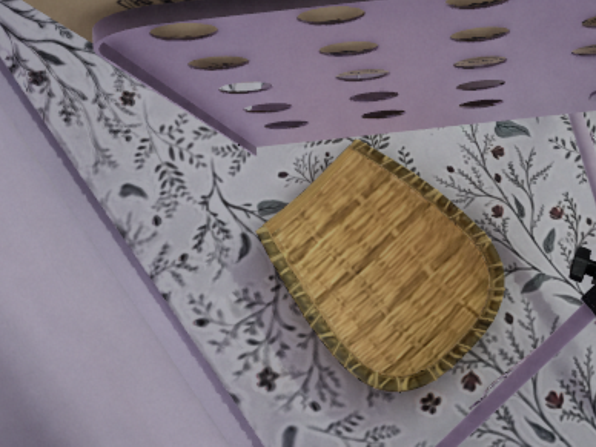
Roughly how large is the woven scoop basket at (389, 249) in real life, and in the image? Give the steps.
Real size ≈ 20.4 cm
Opposite edges: (308, 186), (464, 354)
Size in the image = sqrt((464 - 308)^2 + (354 - 186)^2) = 229 px
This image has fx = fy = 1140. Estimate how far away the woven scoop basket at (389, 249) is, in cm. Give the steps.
Depth = focal length * real size / size in the image = 1140 * 20.4 / 229 = 101.6 cm
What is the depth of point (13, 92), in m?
1.099
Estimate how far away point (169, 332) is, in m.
1.028
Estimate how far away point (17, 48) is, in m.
1.103
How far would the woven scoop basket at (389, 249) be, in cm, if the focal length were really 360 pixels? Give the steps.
Depth = focal length * real size / size in the image = 360 * 20.4 / 229 = 32.1 cm
